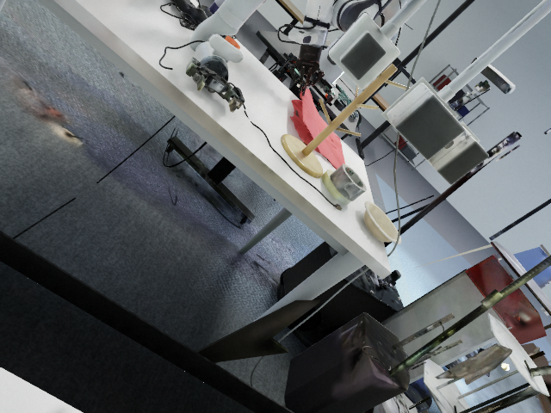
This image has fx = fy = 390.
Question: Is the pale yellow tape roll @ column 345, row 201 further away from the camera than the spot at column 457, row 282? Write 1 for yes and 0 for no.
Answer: 0

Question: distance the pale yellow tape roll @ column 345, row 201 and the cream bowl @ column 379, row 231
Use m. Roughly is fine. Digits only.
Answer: 0.13

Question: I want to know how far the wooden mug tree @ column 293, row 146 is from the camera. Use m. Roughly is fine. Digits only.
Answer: 1.12

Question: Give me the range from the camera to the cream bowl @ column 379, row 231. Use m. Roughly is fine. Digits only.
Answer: 1.13

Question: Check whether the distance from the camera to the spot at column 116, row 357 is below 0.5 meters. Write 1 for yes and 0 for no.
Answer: 0

